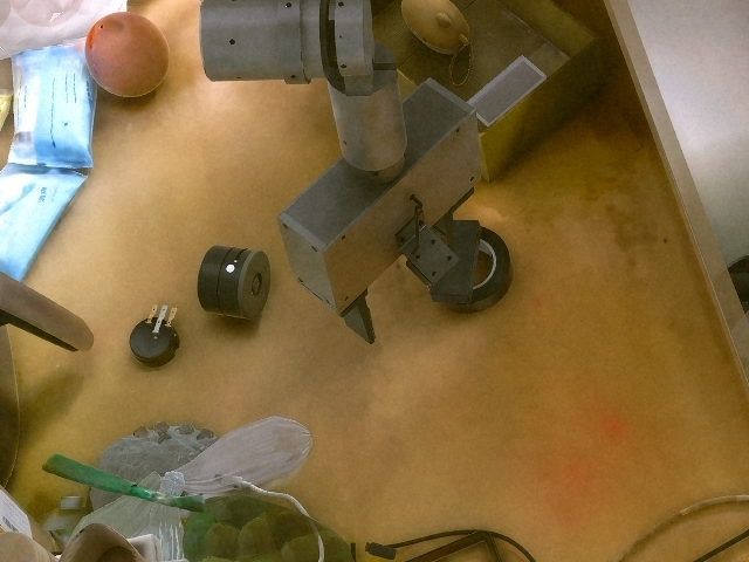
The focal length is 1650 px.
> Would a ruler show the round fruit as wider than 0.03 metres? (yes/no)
yes
